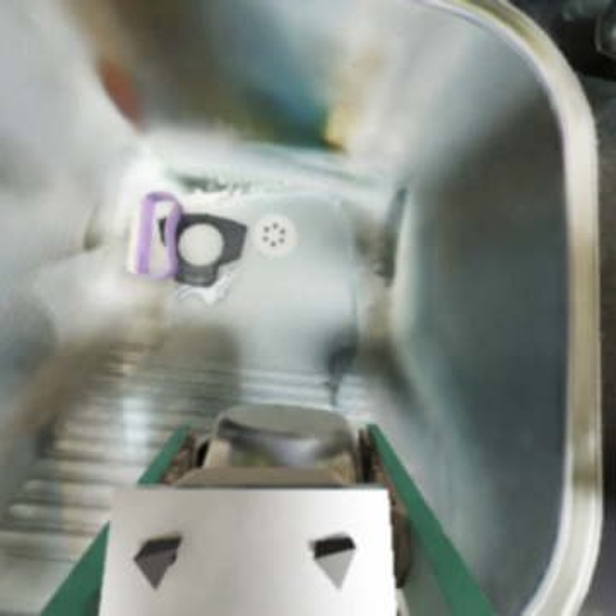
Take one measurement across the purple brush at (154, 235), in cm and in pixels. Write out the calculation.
Real size ≈ 4.8 cm
Edges: (131, 233), (174, 237)
Size in the image = √((174 − 131)² + (237 − 233)²) = 43 px
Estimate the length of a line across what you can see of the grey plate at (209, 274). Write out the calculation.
Real size ≈ 8.4 cm
Edges: (204, 285), (213, 215)
Size in the image = √((213 − 204)² + (285 − 215)²) = 71 px
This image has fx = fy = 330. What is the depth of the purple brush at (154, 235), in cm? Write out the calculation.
Distance from the camera = focal length × real size ÷ size in the image = 330 × 4.8 ÷ 43 = 36.8 cm
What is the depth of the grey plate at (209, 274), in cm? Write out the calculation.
Distance from the camera = focal length × real size ÷ size in the image = 330 × 8.4 ÷ 71 = 39.0 cm
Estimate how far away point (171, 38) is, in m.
0.271
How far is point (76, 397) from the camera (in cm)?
28.3
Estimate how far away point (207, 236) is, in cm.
39.4
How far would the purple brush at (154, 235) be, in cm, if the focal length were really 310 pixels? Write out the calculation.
Distance from the camera = focal length × real size ÷ size in the image = 310 × 4.8 ÷ 43 = 34.6 cm
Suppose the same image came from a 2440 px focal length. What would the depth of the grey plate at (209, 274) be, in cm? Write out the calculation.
Distance from the camera = focal length × real size ÷ size in the image = 2440 × 8.4 ÷ 71 = 288.7 cm
